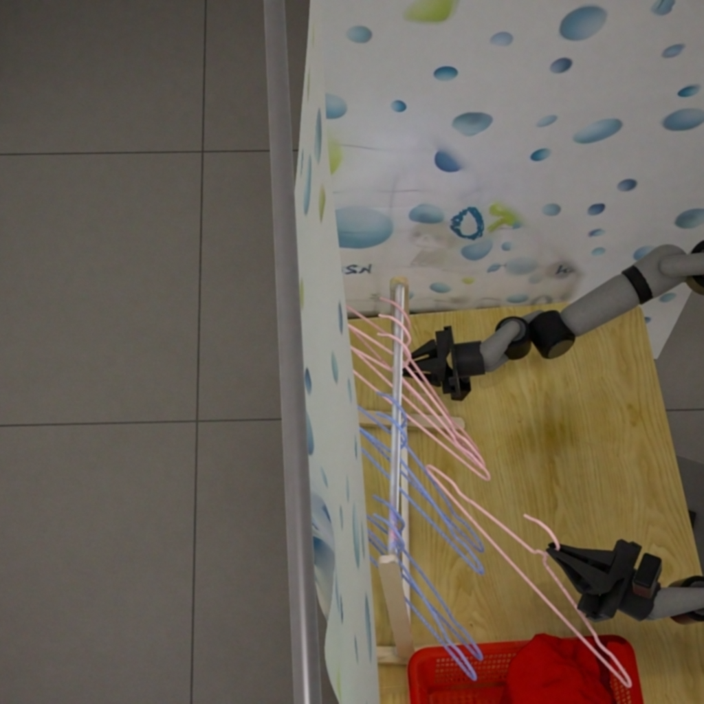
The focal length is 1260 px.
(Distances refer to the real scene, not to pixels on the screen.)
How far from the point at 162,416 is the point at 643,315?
4.045ft

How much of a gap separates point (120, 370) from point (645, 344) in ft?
4.433

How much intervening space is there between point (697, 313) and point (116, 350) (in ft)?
4.823

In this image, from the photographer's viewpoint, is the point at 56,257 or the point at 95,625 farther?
the point at 56,257

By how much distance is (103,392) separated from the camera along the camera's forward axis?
3.054m

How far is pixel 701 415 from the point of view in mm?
3071

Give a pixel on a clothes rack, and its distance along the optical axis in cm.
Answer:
(392,586), 171.4 cm

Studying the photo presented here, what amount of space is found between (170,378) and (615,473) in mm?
1274

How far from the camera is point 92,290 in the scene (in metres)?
3.186

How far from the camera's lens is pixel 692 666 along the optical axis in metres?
2.039

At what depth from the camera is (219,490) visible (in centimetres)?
294.5

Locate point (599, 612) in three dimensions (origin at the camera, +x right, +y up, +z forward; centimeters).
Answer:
(30.8, -32.5, 156.5)

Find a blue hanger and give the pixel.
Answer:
(458,540)

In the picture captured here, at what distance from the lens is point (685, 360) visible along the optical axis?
314.1 cm

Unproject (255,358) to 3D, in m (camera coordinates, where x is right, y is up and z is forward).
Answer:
(-0.239, -0.016, 3.109)

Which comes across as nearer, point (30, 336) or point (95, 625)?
point (95, 625)

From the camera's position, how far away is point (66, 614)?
9.178 feet

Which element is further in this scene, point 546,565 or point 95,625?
point 95,625

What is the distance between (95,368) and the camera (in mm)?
3085

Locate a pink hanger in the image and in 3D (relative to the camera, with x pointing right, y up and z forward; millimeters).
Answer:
[490,540], at (194, -265, 1762)
